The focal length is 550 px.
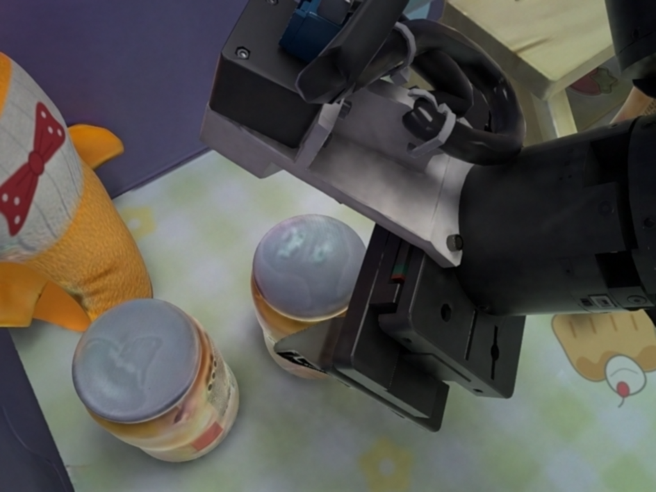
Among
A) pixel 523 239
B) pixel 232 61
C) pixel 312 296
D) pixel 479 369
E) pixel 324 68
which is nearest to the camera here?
pixel 324 68

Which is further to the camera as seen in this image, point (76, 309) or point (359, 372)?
point (76, 309)

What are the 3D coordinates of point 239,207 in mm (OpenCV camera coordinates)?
(-62, -27, 391)

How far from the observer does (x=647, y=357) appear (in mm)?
335

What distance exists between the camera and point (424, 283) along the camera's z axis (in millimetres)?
171

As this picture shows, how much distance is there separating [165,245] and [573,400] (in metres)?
0.28

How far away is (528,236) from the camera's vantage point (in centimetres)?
16.1

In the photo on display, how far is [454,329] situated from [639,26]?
9.8 centimetres

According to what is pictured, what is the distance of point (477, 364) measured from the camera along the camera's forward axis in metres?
0.18

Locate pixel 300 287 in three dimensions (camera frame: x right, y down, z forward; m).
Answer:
(-0.013, 0.020, 0.261)

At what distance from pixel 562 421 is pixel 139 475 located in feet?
0.79

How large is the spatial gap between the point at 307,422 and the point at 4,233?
18.6 cm

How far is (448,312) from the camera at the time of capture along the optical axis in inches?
7.07

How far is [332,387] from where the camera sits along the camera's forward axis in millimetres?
328

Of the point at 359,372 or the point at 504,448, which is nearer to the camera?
the point at 359,372

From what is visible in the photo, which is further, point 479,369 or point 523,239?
point 479,369

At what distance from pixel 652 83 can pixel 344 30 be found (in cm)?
11.0

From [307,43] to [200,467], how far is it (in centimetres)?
25.0

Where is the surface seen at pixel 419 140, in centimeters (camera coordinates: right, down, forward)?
(2.7, -3.1, 16.3)

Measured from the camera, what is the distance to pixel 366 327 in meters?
0.18

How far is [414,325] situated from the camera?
0.17 m

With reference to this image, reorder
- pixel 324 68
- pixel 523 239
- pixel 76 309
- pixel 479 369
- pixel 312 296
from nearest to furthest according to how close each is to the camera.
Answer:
pixel 324 68
pixel 523 239
pixel 479 369
pixel 312 296
pixel 76 309

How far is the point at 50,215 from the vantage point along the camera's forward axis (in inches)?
11.11
